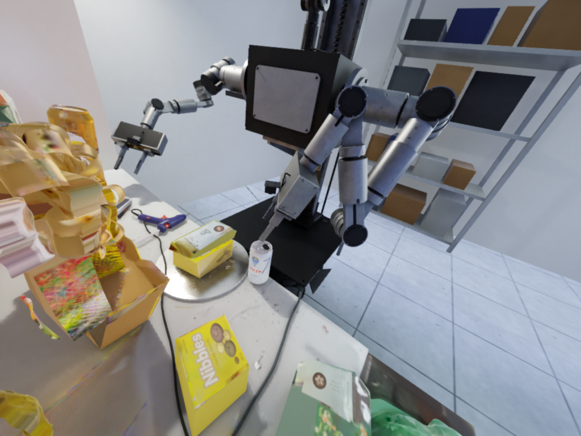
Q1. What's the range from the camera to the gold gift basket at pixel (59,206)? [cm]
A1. 22.4

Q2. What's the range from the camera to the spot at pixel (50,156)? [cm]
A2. 22.6

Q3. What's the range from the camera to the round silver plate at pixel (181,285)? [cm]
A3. 51.5

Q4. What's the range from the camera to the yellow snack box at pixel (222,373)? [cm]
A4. 33.1

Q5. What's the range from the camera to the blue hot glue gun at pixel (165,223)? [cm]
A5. 67.7

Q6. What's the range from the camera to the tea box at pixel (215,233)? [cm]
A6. 55.8

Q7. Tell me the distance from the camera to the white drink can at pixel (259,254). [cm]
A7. 50.1

